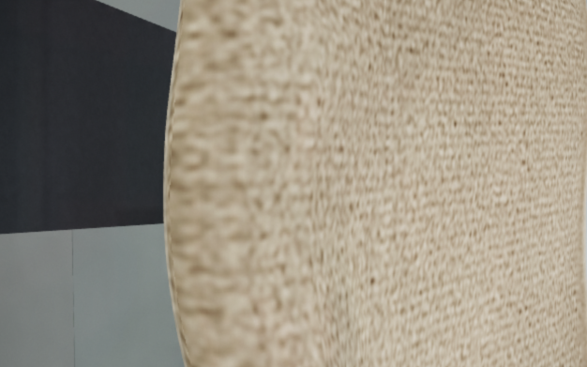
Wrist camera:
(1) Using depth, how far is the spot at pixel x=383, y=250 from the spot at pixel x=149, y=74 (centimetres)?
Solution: 37.3 cm
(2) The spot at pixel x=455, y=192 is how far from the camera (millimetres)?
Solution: 160 mm
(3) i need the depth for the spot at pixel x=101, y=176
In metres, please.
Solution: 0.429 m
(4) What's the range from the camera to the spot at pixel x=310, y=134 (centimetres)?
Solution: 10.8 cm
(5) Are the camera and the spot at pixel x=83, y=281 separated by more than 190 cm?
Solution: no
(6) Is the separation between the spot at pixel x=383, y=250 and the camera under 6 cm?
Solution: no
